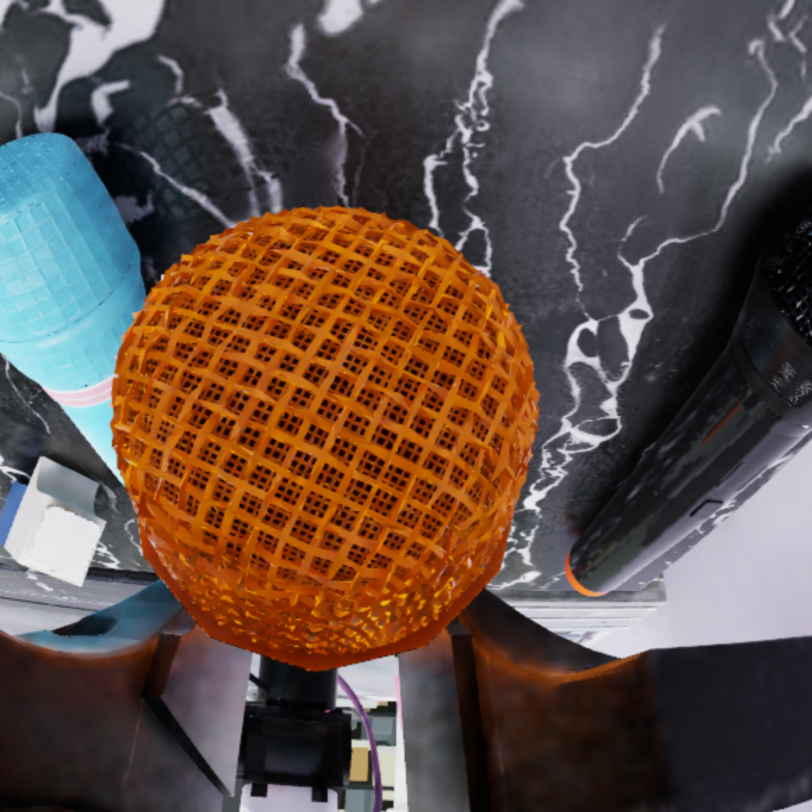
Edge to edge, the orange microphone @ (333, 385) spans 0.036 m.
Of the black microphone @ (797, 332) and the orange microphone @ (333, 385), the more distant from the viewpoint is the black microphone.
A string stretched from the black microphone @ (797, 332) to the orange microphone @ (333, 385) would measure 0.126 m.
